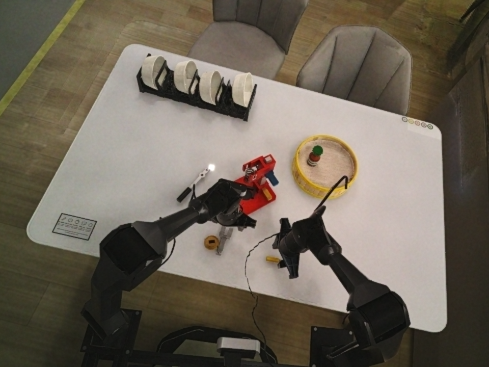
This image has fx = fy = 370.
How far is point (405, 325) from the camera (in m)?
0.685
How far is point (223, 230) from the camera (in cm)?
109.2
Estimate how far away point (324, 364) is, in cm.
96.7
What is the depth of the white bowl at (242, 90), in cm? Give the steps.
True span ≈ 10.3 cm
Opposite edges: (242, 74), (242, 105)
Span in the image = 105 − 74 = 31 px
Depth = focal length × true span ÷ span in the image = 370 × 10.3 ÷ 31 = 122.9 cm
